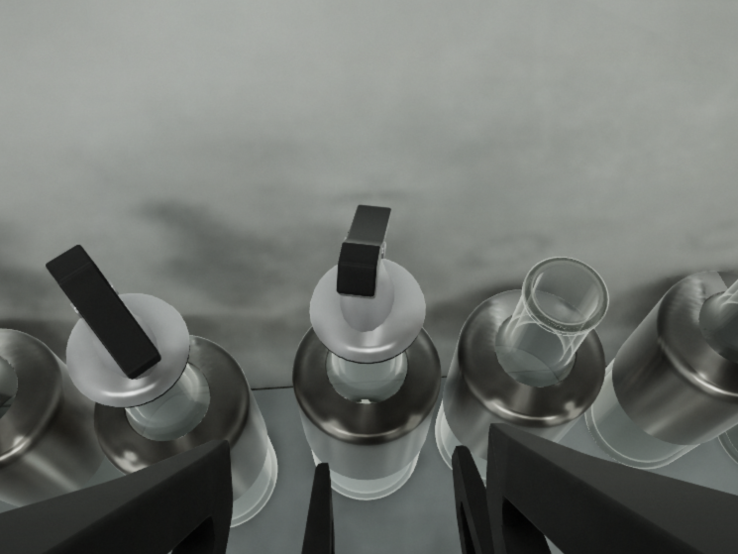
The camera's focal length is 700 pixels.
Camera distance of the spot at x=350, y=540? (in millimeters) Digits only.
323
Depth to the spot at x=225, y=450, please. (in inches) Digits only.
4.7
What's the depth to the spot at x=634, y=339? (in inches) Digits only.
11.3
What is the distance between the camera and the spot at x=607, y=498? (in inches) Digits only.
2.6
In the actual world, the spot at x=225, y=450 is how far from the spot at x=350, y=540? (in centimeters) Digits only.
22.4
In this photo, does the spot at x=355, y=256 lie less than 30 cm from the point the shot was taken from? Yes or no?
yes
